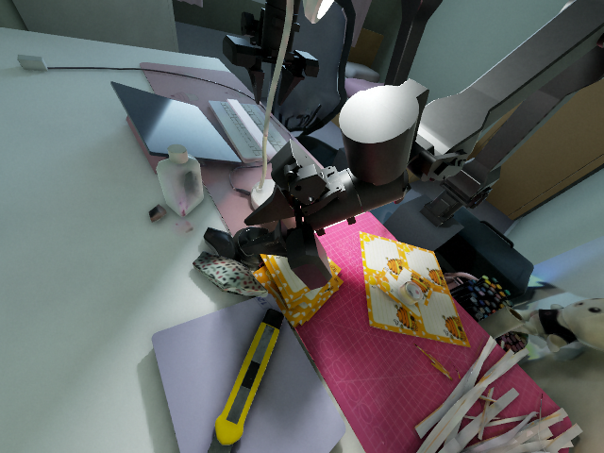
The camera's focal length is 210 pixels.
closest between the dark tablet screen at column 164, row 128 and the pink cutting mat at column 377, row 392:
The pink cutting mat
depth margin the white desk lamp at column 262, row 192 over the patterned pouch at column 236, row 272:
12.1 centimeters
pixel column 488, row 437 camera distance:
26.8 centimeters
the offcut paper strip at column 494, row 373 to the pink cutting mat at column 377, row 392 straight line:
20.9 centimeters
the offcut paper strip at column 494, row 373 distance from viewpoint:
31.8 centimeters
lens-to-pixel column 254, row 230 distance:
34.3 centimeters
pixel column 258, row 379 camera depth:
20.9 centimeters
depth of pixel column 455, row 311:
37.8 centimeters
